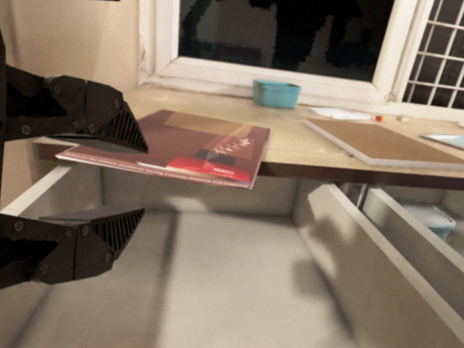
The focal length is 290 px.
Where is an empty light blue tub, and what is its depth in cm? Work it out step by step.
Position in the image: (281, 99)
Endpoints: (253, 92), (298, 97)
Size in the image = √((298 - 253)² + (97 - 92)²) = 45 px
True size ≈ 13.2 cm
Distance = focal length · true size / size in the image = 290 · 13.2 / 45 = 85.1 cm
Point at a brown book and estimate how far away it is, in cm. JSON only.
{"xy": [398, 151], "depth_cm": 50.6}
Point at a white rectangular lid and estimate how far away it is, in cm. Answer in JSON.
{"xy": [338, 111], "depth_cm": 93.1}
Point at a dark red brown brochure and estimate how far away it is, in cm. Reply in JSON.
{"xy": [205, 139], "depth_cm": 43.9}
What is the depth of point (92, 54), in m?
0.510
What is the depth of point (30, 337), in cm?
28.1
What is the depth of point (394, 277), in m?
0.270
